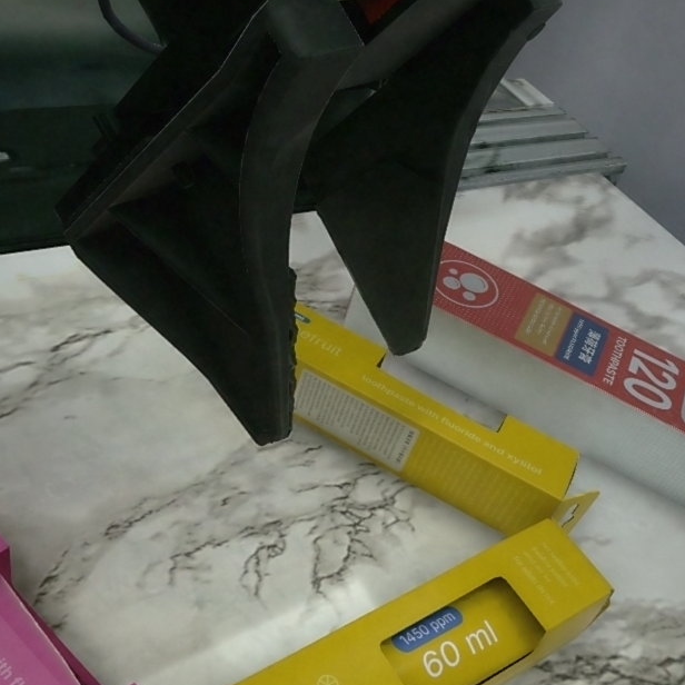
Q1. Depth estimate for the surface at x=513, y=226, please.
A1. Estimated at 547 millimetres.

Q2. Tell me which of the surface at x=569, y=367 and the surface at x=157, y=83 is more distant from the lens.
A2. It's the surface at x=569, y=367.

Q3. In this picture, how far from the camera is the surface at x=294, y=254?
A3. The surface at x=294, y=254 sits about 465 millimetres away.

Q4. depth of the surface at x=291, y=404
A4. Around 226 millimetres.

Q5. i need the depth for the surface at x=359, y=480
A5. 359 millimetres.

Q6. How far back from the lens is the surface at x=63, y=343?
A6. Maybe 373 millimetres.

